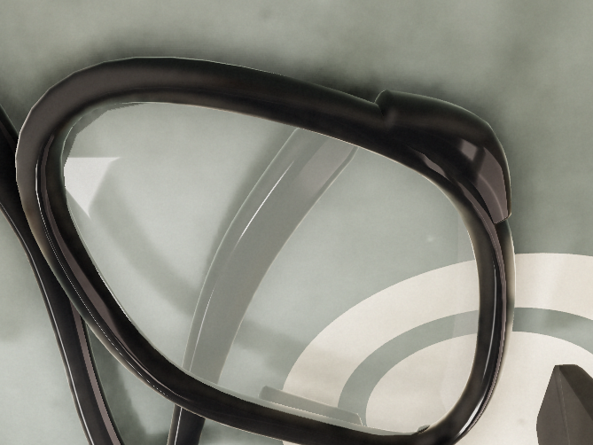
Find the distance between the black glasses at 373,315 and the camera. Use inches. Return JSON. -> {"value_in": 4.3}
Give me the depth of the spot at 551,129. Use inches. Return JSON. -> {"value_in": 4.0}
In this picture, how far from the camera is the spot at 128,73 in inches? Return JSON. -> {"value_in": 3.3}
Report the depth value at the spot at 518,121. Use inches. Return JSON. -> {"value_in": 3.9}
